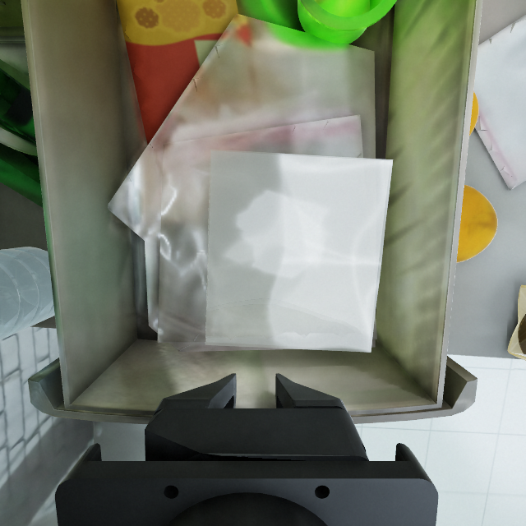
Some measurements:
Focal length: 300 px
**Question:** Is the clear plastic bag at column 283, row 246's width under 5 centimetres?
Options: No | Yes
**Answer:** No

